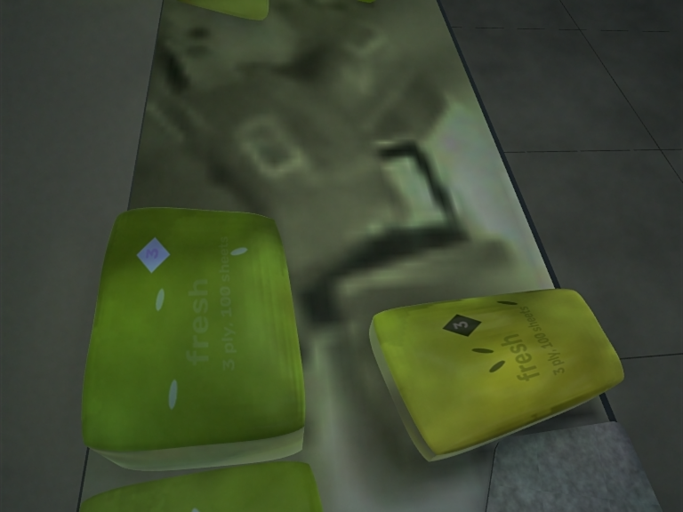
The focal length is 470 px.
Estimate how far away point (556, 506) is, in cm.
23.2
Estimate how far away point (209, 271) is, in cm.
21.7
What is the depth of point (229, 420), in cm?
18.5
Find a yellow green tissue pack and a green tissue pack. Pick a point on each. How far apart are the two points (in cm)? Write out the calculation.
Yellow green tissue pack: at (469, 351), depth ≈ 23.9 cm
Green tissue pack: at (224, 314), depth ≈ 20.6 cm
Gap across the image ≈ 11.8 cm
Depth gap = 23.9 - 20.6 = 3.3 cm
Distance = √(gap across the image² + depth gap²) = √(11.8² + 3.3²) = 12.3 cm
